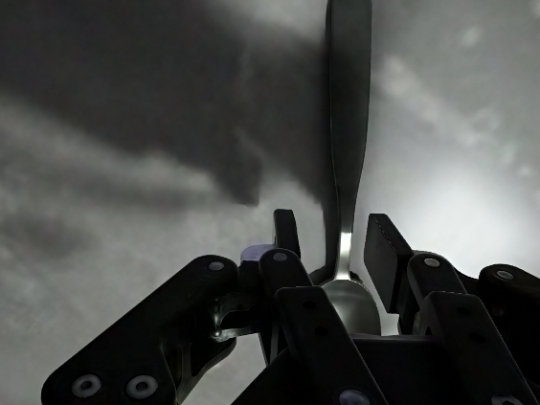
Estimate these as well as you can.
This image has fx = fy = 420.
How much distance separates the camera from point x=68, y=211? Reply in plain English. From the viewpoint of this photo, point x=68, y=211 is 192 millimetres away.
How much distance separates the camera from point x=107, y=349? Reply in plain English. From the viewpoint of this photo, point x=107, y=349 is 85 millimetres away.
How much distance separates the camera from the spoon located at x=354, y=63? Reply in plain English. From the viewpoint of this photo, the spoon located at x=354, y=63 is 163 millimetres away.
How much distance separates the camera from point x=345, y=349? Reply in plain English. From the viewpoint of this photo, point x=345, y=349 is 83 millimetres away.
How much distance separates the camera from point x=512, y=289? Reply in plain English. From the viewpoint of this photo, point x=512, y=289 is 115 millimetres away.
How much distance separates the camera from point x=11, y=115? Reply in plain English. From the viewpoint of this photo, point x=11, y=115 is 175 millimetres away.
